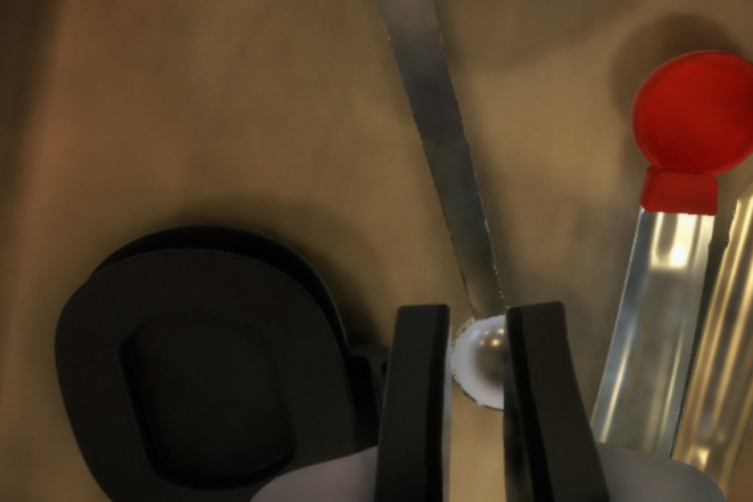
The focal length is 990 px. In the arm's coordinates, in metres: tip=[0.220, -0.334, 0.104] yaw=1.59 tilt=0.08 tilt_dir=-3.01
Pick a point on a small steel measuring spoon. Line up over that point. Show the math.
Small steel measuring spoon: pixel (422, 58)
Spot straight below the gripper: (474, 197)
Error right in the picture ~ -0.010 m
Error up in the picture ~ 0.025 m
Picture right, in the arm's axes = (cos(yaw), sin(yaw)) = (cos(1.59), sin(1.59)) = (-0.019, 1.000)
Picture up, in the arm's axes = (-sin(yaw), cos(yaw)) = (-1.000, -0.019)
Move = error right * picture right + error up * picture up = -0.010 * (-0.019, 1.000) + 0.025 * (-1.000, -0.019) = (-0.025, -0.010) m
Goal = tip + move = (0.220, -0.334) + (-0.025, -0.010) = (0.195, -0.344) m
Length of the move = sqrt((-0.025)**2 + (-0.010)**2) = 0.027 m
Lined up before the move (within 0.02 m)? 0.027 >= 0.02, so no
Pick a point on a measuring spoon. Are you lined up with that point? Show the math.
Measuring spoon: pixel (729, 102)
Spot straight below the gripper: (474, 197)
Error right in the picture ~ 0.045 m
Error up in the picture ~ 0.017 m
Picture right, in the arm's axes = (cos(yaw), sin(yaw)) = (cos(1.59), sin(1.59)) = (-0.019, 1.000)
Picture up, in the arm's axes = (-sin(yaw), cos(yaw)) = (-1.000, -0.019)
Move = error right * picture right + error up * picture up = 0.045 * (-0.019, 1.000) + 0.017 * (-1.000, -0.019) = (-0.018, 0.045) m
Goal = tip + move = (0.220, -0.334) + (-0.018, 0.045) = (0.202, -0.289) m
Length of the move = sqrt((-0.018)**2 + 0.045**2) = 0.048 m
Lined up (within 0.02 m)? 0.048 >= 0.02, so no
